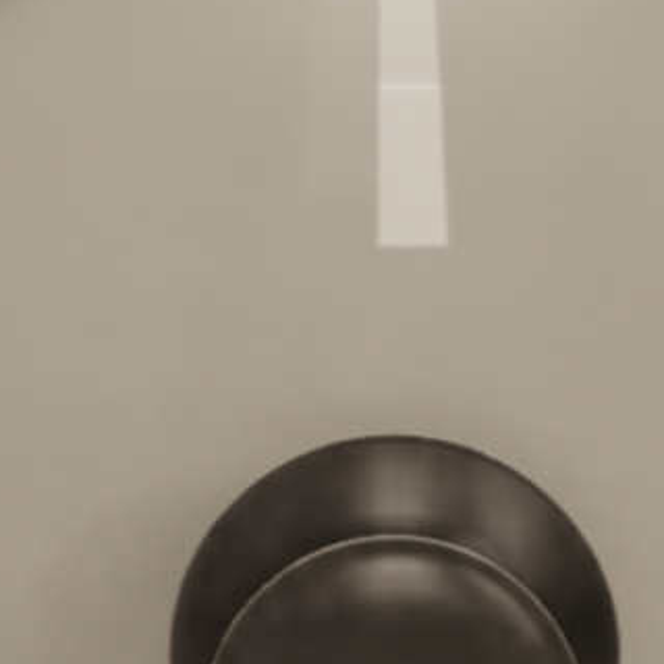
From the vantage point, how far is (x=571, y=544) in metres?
0.159

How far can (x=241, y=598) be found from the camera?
0.522 feet

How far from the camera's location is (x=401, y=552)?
0.451ft

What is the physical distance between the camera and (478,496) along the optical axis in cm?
15.8

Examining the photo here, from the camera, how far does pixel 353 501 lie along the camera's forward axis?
15.8 cm

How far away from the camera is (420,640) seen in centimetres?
13.6

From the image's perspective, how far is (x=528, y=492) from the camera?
0.159 meters
